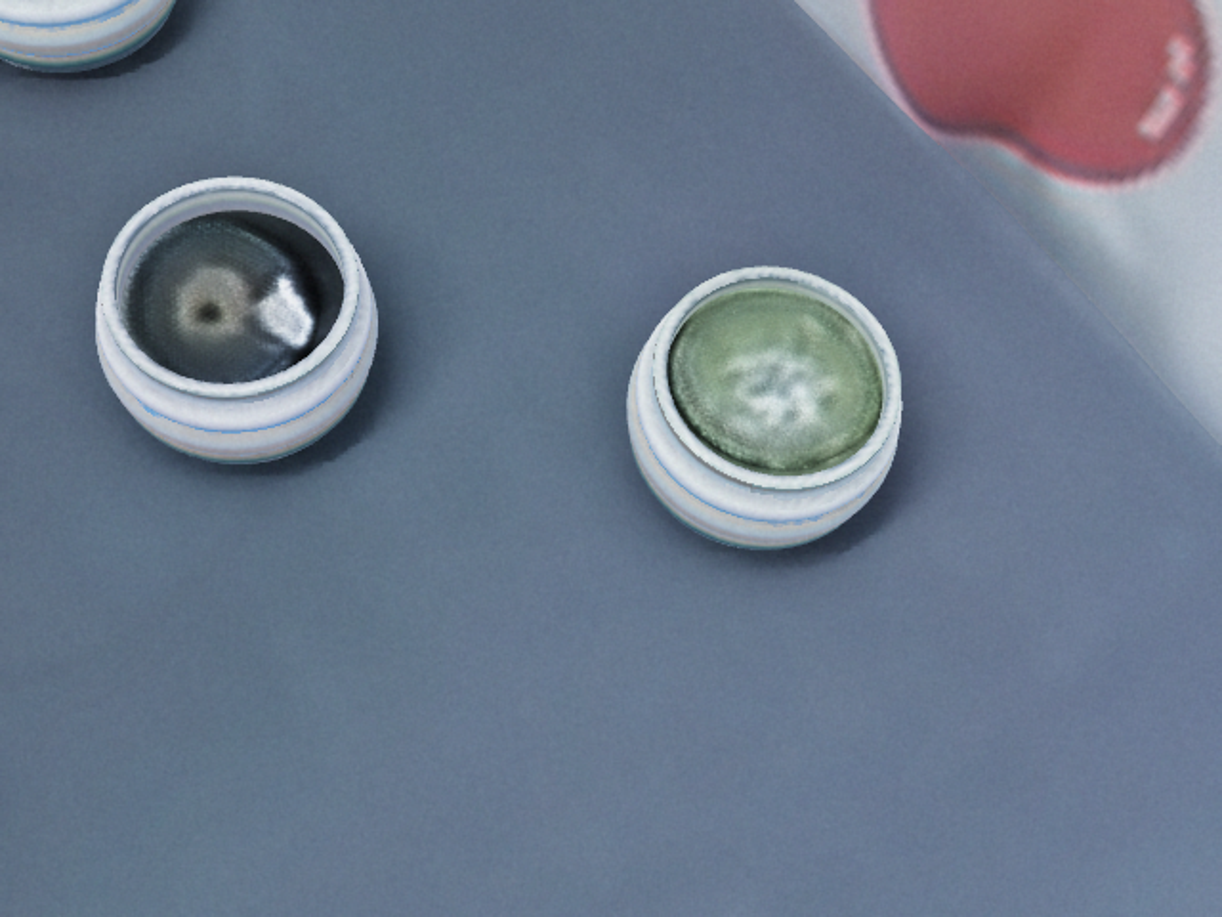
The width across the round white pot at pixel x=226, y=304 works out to 6.3 centimetres.
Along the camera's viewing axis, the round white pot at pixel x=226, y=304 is 41.0 centimetres out.
